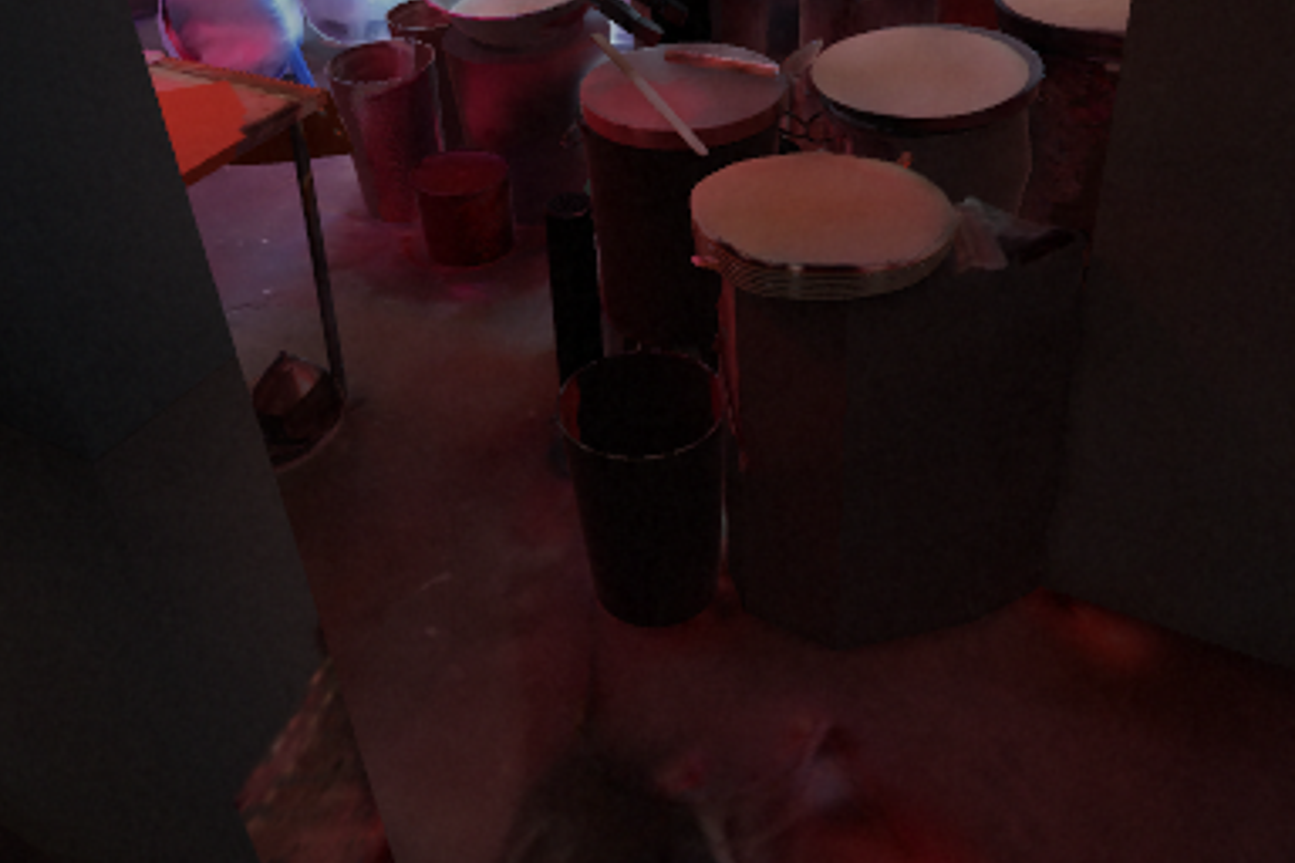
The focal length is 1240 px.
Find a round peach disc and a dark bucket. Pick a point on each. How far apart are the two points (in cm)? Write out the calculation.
Round peach disc: at (807, 207), depth ≈ 189.7 cm
Dark bucket: at (628, 443), depth ≈ 236.0 cm
Gap across the image ≈ 49.2 cm
Depth gap = 236.0 - 189.7 = 46.3 cm
Total distance = √(gap across the image² + depth gap²) = √(49.2² + 46.3²) = 67.6 cm
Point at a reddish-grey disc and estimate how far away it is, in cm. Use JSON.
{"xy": [743, 99], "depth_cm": 225.4}
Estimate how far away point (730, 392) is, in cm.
208.1
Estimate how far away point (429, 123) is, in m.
3.486
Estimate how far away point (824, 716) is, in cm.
208.3
